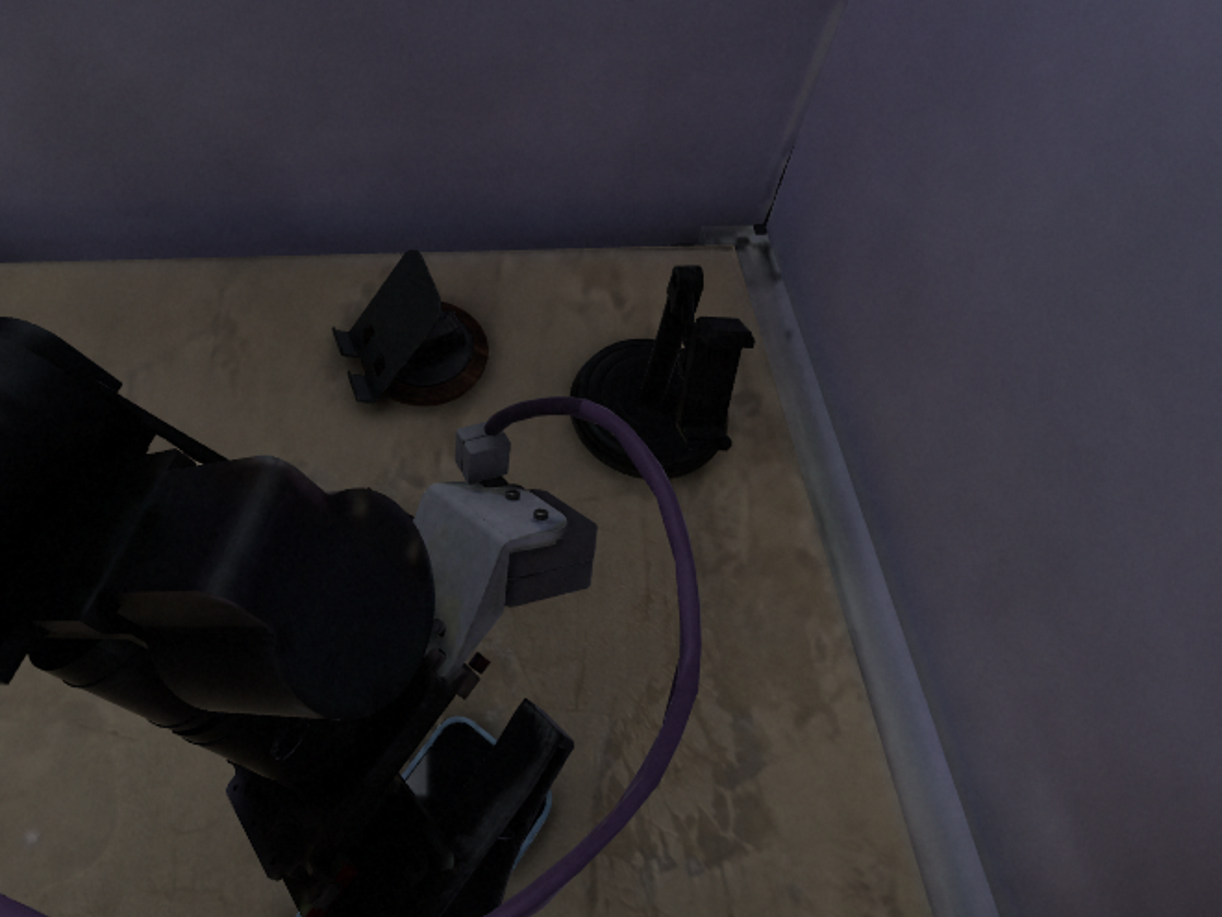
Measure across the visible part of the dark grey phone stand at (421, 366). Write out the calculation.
True span ≈ 9.3 cm
Opposite edges: (368, 304), (450, 401)
Span in the image = √((450 − 368)² + (401 − 304)²) = 127 px
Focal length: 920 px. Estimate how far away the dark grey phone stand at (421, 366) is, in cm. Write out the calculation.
Distance from the camera = focal length × true span / span in the image = 920 × 9.3 / 127 = 67.4 cm
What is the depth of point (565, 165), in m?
0.737
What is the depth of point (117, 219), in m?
0.753
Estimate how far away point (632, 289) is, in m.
0.737
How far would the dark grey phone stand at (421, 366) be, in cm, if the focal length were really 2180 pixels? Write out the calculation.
Distance from the camera = focal length × true span / span in the image = 2180 × 9.3 / 127 = 159.6 cm
